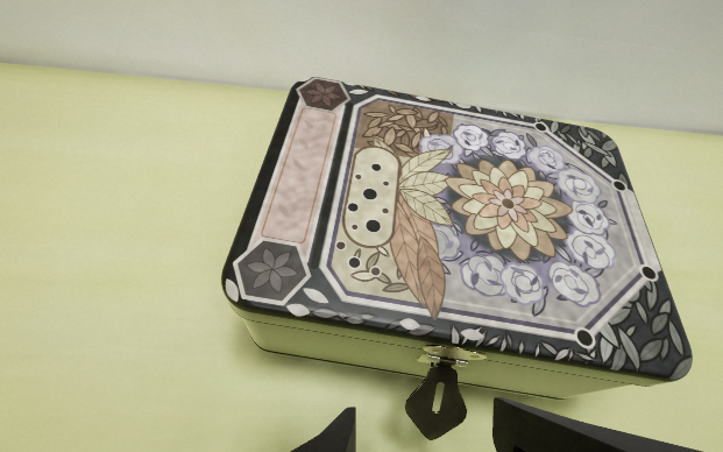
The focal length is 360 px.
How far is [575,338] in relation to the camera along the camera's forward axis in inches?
4.95

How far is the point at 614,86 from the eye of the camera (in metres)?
0.281

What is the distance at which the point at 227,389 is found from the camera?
16.6 centimetres

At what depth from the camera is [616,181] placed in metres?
0.170

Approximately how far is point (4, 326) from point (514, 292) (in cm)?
22.9

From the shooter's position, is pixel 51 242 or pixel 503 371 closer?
pixel 503 371

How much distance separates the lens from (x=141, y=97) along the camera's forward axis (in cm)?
25.6

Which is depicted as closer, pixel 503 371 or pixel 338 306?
pixel 338 306

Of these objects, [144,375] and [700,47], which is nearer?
[144,375]

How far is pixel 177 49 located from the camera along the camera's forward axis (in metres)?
0.252

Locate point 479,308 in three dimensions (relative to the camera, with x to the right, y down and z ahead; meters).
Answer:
(0.042, 0.029, 0.127)

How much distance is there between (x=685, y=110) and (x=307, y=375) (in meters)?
0.361

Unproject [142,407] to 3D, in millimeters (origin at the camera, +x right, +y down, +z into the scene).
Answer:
(-97, 80, 158)

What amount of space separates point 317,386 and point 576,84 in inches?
11.31

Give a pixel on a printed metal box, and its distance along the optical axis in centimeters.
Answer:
(420, 244), 13.8 centimeters

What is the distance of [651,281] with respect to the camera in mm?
142

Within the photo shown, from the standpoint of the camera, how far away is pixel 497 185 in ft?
0.522

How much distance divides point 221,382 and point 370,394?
2.77 inches
